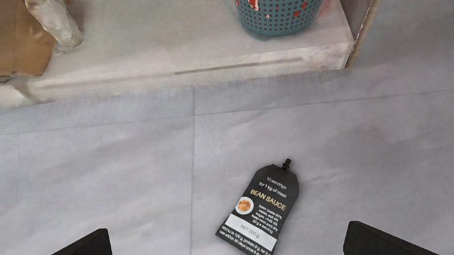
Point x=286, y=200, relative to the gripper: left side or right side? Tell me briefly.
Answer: Right, that's it.
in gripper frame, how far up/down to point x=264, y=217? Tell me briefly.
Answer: It's 24.8 centimetres down.
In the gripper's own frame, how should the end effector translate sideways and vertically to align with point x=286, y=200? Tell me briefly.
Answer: You'd move 13.7 centimetres right and 22.5 centimetres down.
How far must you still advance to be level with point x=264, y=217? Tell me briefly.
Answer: That'd be 33.9 centimetres.
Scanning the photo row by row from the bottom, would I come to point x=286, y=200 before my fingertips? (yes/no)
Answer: No.
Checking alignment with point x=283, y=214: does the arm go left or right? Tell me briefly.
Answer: I'm going with right.
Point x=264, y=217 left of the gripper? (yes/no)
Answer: No
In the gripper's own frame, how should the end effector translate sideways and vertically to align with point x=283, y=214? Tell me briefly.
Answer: It's 13.0 centimetres right and 24.4 centimetres down.
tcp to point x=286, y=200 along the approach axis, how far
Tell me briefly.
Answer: Roughly 36.2 centimetres.
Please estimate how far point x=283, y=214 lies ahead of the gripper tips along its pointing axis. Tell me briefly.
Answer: 34.3 centimetres ahead.
